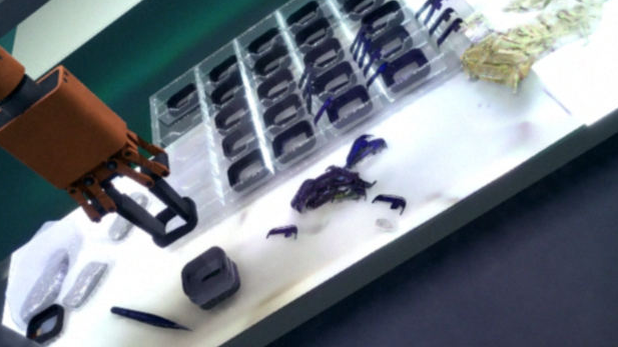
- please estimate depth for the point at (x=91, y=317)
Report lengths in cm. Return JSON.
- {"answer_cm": 80}
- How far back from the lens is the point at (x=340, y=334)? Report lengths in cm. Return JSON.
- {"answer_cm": 158}
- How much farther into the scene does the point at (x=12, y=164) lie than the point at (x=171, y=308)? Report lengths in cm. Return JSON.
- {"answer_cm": 46}
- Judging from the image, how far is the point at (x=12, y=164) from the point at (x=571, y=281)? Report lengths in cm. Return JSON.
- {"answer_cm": 111}
